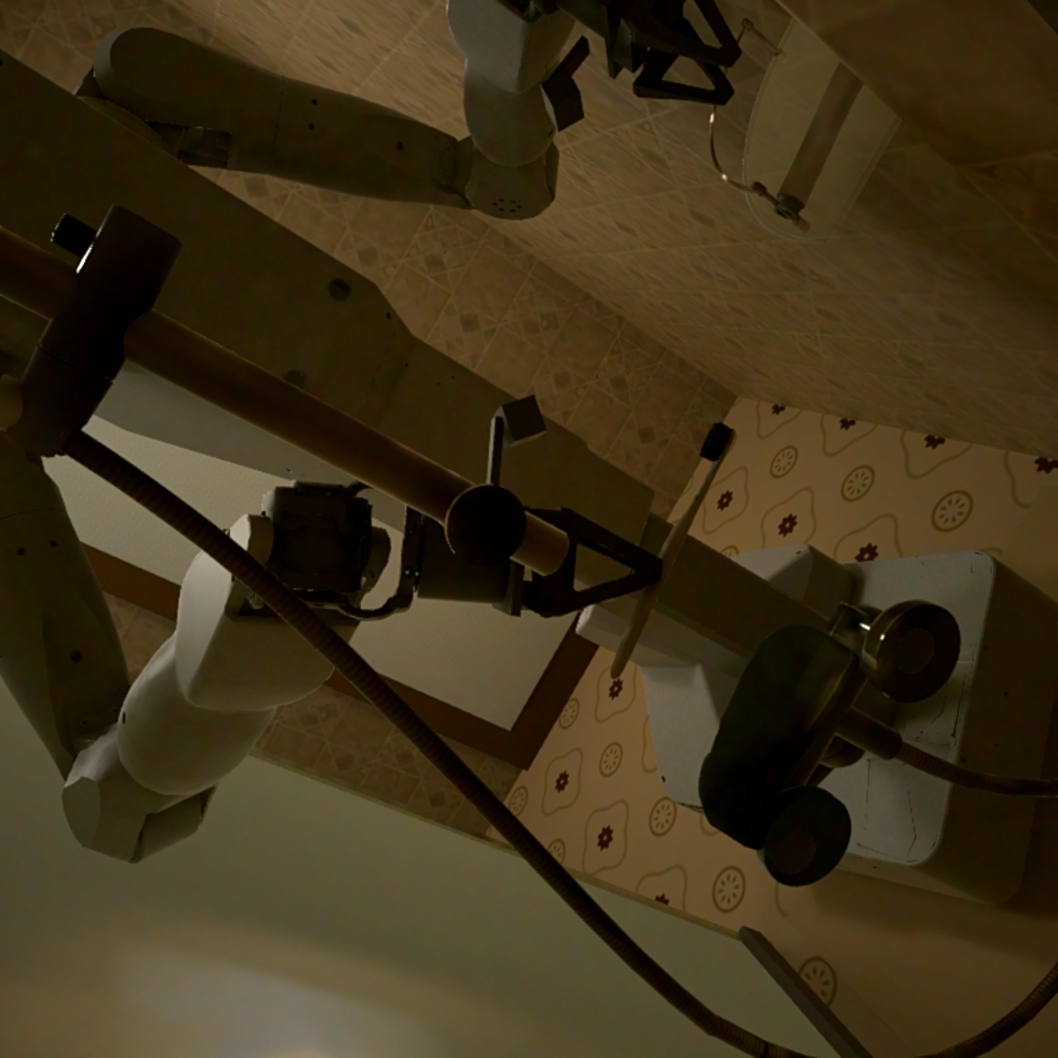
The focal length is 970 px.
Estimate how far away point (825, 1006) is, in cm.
166.0
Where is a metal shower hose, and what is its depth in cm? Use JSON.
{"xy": [270, 584], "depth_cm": 48.0}
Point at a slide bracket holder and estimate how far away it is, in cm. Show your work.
Location: (109, 258)
Opposite edges: (14, 443), (133, 212)
Apparent size = √((133 − 14)² + (443 − 212)²) = 260 px
Physical size ≈ 11.4 cm
Depth = focal length × physical size ÷ apparent size = 970 × 11.4 ÷ 260 = 42.5 cm
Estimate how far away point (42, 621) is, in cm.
89.6
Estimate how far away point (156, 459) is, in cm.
229.4
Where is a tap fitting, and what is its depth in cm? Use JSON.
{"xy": [812, 830], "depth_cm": 60.6}
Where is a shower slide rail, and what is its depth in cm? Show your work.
Location: (189, 357)
Opposite edges: (124, 340), (562, 564)
Apparent size = √((562 − 124)² + (564 − 340)²) = 492 px
Physical size ≈ 24.3 cm
Depth = focal length × physical size ÷ apparent size = 970 × 24.3 ÷ 492 = 47.9 cm
